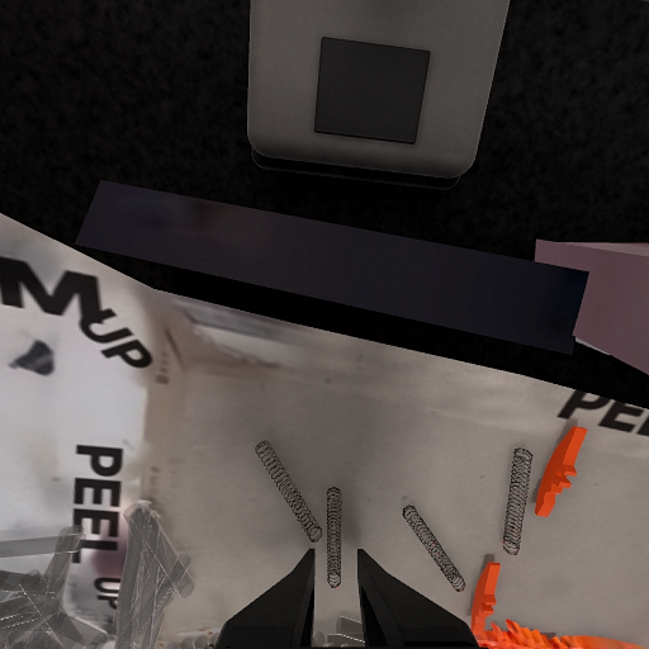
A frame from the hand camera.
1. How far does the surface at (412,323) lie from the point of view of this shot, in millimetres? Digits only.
862
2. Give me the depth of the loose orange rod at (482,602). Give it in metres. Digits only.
0.150
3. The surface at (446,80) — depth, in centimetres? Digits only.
52.6
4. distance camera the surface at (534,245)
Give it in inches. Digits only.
31.6
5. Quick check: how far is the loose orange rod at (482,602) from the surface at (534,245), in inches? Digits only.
35.8
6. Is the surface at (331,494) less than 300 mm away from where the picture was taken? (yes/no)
yes
